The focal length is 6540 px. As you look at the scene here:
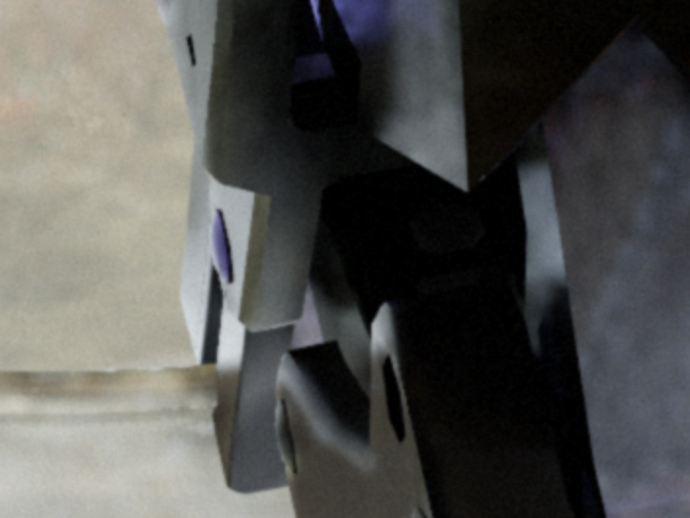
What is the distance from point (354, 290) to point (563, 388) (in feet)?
0.157

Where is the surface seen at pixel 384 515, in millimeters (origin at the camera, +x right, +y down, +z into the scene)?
(2, 16, 399)

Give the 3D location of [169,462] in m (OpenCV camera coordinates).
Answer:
(-0.013, 0.015, 0.492)

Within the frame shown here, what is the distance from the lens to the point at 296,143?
0.420m

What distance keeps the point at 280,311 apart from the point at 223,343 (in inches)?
1.16

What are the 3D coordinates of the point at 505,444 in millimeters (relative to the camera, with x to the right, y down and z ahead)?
(9, 11, 382)

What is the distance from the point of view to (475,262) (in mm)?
435

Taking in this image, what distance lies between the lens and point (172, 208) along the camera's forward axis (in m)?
0.609

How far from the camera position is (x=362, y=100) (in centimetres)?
40.8

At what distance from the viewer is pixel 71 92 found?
60.9 centimetres

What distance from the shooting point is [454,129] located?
377 mm

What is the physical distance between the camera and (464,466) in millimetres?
382

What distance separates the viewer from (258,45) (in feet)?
1.334

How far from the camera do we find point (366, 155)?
42.4 cm
